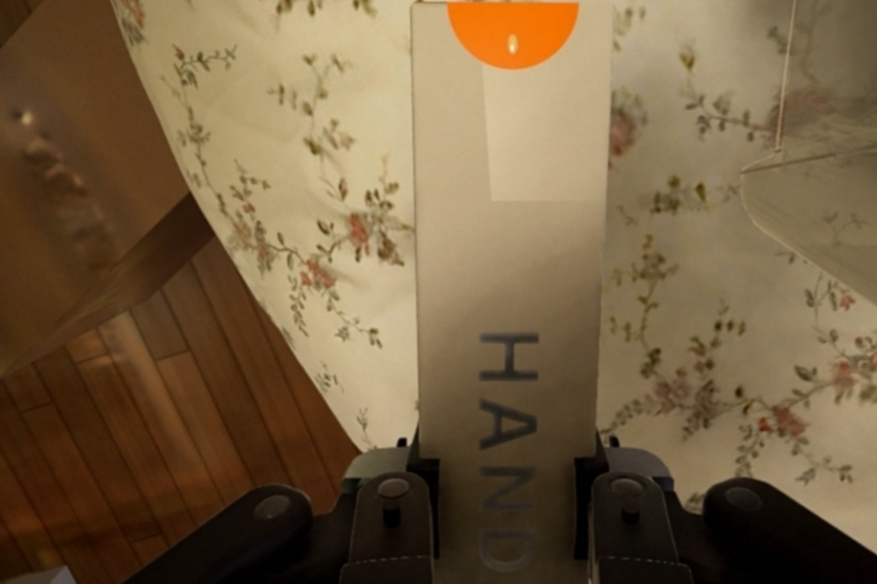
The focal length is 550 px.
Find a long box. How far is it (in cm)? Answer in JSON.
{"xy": [539, 246], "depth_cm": 9.8}
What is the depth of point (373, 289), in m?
0.36
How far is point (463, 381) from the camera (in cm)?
10.3
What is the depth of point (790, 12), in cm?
30.9
